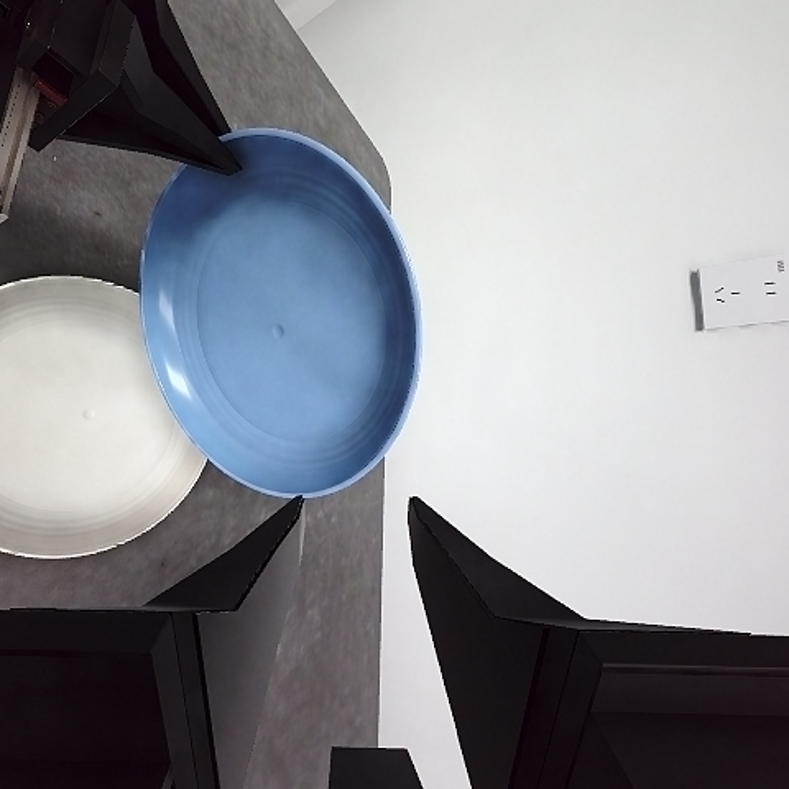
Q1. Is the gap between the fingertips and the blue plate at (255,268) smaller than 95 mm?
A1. no

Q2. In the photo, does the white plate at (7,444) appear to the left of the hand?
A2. yes

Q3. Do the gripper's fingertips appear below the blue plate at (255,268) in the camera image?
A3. Yes.

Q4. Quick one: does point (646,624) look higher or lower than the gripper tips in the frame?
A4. Lower.

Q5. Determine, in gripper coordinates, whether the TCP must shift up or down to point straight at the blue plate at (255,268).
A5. Up.

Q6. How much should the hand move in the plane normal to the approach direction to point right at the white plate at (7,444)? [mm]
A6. 228 mm left and 31 mm down.

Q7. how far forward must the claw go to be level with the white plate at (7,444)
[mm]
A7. 117 mm.

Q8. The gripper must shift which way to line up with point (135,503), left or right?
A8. Left!

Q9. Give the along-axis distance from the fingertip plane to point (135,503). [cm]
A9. 16.1 cm forward.

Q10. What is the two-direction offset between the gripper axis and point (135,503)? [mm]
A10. 179 mm left and 105 mm down.

